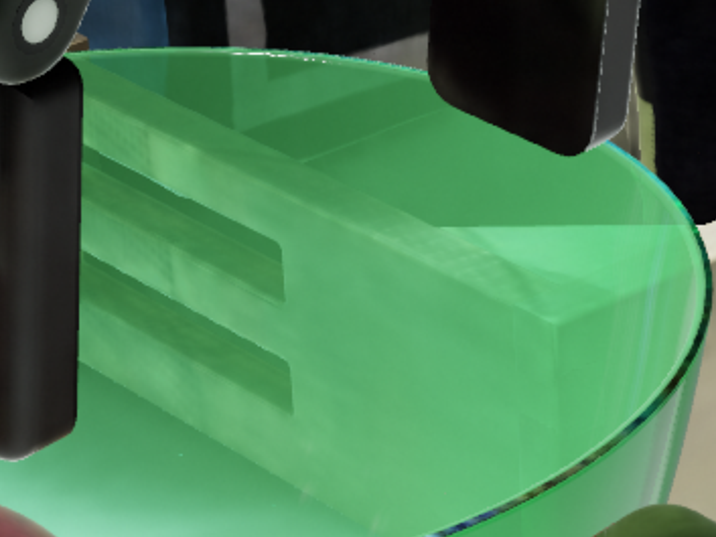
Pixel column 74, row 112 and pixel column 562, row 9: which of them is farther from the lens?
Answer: pixel column 562, row 9
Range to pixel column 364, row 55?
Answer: 66.5 centimetres
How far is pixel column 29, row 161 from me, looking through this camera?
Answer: 29.3 centimetres
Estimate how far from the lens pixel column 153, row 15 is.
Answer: 63.6 centimetres
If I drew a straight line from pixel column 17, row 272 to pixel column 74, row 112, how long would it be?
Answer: 1.5 centimetres
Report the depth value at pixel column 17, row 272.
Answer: 29.8 centimetres
